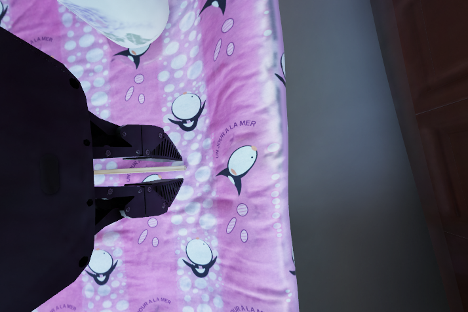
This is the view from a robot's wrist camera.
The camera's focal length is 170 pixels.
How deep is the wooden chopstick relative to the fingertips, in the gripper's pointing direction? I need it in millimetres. 24 mm
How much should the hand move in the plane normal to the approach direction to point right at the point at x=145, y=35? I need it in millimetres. 39 mm to the left and 170 mm up
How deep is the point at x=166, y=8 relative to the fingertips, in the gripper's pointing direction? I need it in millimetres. 15 mm
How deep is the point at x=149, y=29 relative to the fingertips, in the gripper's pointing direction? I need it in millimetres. 8 mm
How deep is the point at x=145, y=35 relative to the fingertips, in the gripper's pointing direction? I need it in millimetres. 12 mm
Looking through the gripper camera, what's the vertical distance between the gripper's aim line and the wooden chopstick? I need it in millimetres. 3 mm down
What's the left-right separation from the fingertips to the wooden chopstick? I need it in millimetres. 111 mm to the left
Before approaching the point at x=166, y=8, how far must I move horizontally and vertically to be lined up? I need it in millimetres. 13 mm to the left and 204 mm up
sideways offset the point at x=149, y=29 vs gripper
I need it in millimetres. 32 mm to the left
